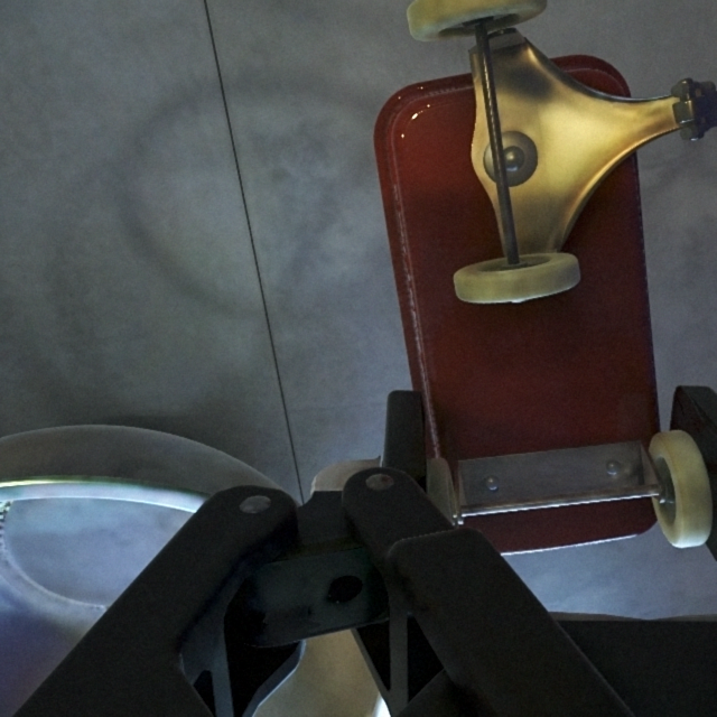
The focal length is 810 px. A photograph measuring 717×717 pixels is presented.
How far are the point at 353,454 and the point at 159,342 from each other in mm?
86

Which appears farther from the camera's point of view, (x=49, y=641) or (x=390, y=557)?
(x=49, y=641)

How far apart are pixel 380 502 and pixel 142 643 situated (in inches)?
1.55

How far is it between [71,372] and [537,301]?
0.569ft

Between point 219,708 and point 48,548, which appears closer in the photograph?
point 219,708

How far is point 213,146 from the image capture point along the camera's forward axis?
231 mm

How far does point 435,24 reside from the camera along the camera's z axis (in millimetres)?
123

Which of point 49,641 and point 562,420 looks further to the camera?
point 49,641

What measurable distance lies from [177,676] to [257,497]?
0.036 m

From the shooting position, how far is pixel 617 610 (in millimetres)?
385

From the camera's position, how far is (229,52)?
8.56 inches

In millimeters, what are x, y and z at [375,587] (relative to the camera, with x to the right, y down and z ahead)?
(3, 34, 120)

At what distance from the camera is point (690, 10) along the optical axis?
0.228 metres

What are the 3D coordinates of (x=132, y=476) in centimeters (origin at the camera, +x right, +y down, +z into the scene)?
(-5.9, 3.1, 21.2)

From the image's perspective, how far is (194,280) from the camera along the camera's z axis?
10.03 inches

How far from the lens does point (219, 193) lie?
0.240 metres

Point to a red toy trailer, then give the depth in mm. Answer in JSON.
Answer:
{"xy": [530, 242], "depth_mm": 148}

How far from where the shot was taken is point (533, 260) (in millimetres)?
140
